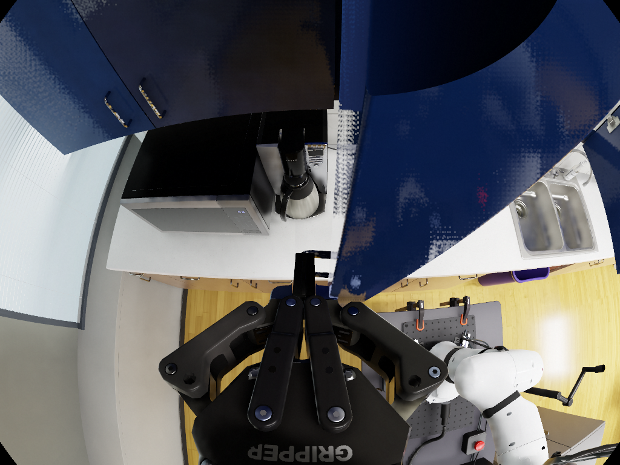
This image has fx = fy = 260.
How far does the steel coffee carafe located at (302, 206) lie from the point of view of this shot?
A: 94.2 cm
B: 188.7 cm
C: 378.2 cm
D: 47.0 cm
A

does the point at (263, 304) sit further than 240 cm away from the lens
A: Yes
B: No
B

Could you estimate how far the point at (100, 216) is from the camera?
A: 124.2 cm
B: 213.6 cm
A

